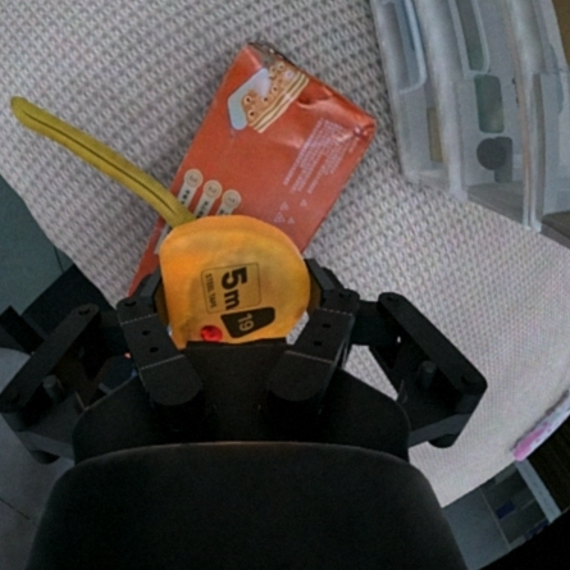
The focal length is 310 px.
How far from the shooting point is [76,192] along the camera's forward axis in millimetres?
185

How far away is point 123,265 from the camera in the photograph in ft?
0.712

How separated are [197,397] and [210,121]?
0.135m

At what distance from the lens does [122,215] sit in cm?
20.0

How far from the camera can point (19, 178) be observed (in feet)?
0.553

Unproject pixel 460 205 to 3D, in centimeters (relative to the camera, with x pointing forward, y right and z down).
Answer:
(23.4, 15.5, -6.6)

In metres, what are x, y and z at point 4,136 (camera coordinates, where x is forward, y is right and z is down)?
(0.149, -0.221, -0.115)

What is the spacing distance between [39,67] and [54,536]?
0.885ft

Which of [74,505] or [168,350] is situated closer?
[74,505]

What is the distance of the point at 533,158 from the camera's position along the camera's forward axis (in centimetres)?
9.1

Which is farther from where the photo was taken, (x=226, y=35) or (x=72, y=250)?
(x=72, y=250)

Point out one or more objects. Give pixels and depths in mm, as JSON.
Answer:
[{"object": "yellow tape measure", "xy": [236, 295], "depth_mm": 132}]

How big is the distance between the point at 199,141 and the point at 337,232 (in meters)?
0.127

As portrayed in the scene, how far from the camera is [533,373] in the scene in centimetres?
39.4

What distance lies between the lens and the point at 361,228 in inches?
9.13

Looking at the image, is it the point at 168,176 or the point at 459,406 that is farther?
the point at 168,176

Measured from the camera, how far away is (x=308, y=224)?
0.172m

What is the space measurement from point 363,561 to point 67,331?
4.16 inches
